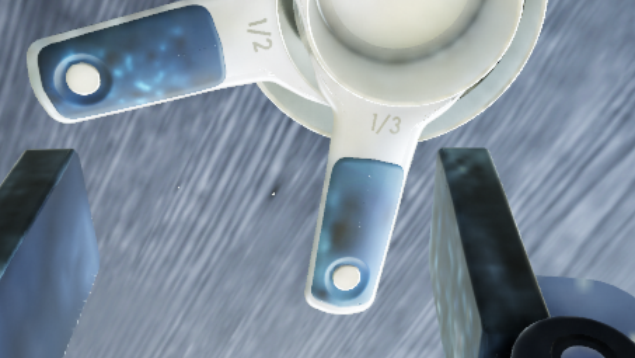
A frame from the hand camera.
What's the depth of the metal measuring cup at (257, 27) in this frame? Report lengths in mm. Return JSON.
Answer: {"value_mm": 200}
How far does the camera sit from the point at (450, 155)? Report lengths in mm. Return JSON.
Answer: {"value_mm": 99}
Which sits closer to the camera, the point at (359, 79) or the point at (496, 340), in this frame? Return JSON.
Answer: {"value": "point at (496, 340)"}
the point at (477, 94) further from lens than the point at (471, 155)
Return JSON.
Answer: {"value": true}
